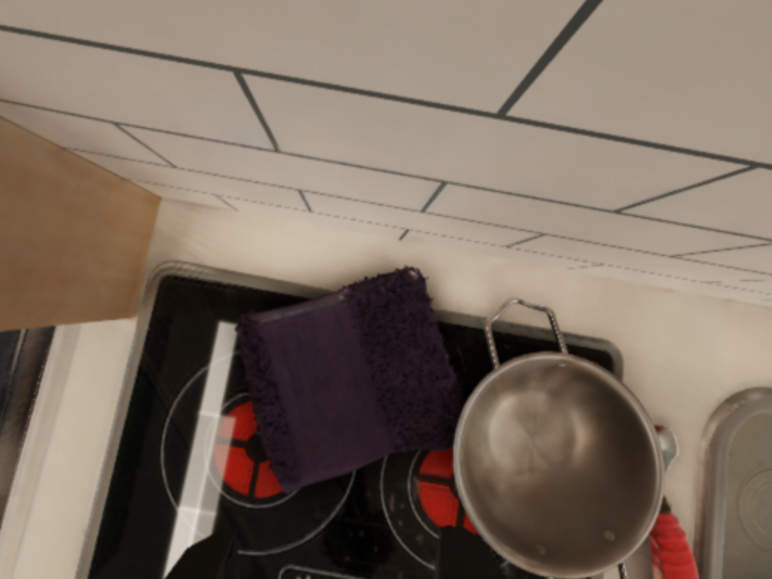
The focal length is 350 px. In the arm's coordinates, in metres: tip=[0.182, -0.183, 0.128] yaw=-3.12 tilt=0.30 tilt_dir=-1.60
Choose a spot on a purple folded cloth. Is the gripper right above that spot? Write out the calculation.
Purple folded cloth: pixel (322, 374)
Spot straight below the gripper: (346, 432)
Offset right in the image ≈ -0.012 m
Offset up in the image ≈ 0.028 m
Image right, in the arm's axes = (cos(yaw), sin(yaw)) = (cos(-3.12), sin(-3.12)) = (-1.000, -0.022)
Image up, in the arm's axes = (-sin(yaw), cos(yaw)) = (0.022, -1.000)
Move = offset right × image right + offset up × image up = -0.012 × (-1.000, -0.022) + 0.028 × (0.022, -1.000) = (0.013, -0.028) m
Goal = tip + move = (0.182, -0.183) + (0.013, -0.028) = (0.195, -0.211) m
Distance to move = √(0.013² + (-0.028)²) = 0.031 m
Lined up (within 0.02 m)? 0.031 ≥ 0.02, so no
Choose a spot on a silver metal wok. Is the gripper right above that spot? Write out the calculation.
Silver metal wok: pixel (574, 480)
Spot straight below the gripper: (346, 432)
Offset right in the image ≈ 0.123 m
Offset up in the image ≈ -0.031 m
Image right, in the arm's axes = (cos(yaw), sin(yaw)) = (cos(-3.12), sin(-3.12)) = (-1.000, -0.022)
Image up, in the arm's axes = (-sin(yaw), cos(yaw)) = (0.022, -1.000)
Move = offset right × image right + offset up × image up = 0.123 × (-1.000, -0.022) + (-0.031) × (0.022, -1.000) = (-0.124, 0.028) m
Goal = tip + move = (0.182, -0.183) + (-0.124, 0.028) = (0.058, -0.155) m
Distance to move = √((-0.124)² + 0.028²) = 0.127 m
Lined up (within 0.02 m)? 0.127 ≥ 0.02, so no
